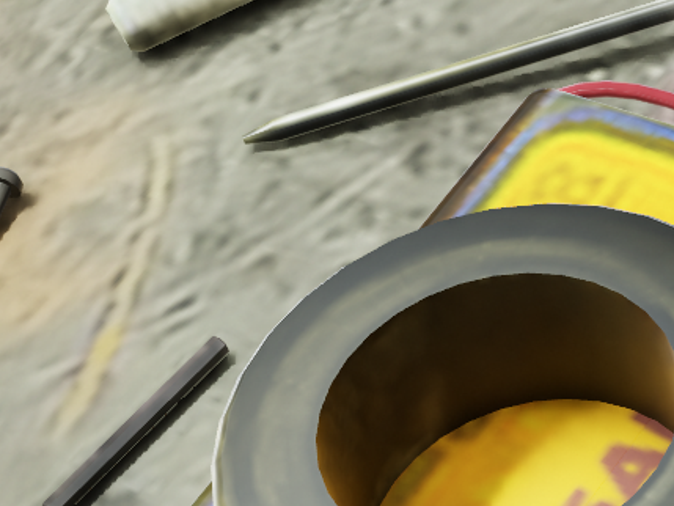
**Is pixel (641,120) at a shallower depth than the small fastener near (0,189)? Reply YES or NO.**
YES.

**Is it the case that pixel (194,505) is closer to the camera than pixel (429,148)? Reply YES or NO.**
YES.

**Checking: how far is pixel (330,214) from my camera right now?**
Approx. 20.7in.

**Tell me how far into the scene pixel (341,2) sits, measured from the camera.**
Approx. 22.2in.

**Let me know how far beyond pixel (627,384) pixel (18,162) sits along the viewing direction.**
Approx. 10.2in.

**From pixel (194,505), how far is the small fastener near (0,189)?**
Approx. 9.6in.

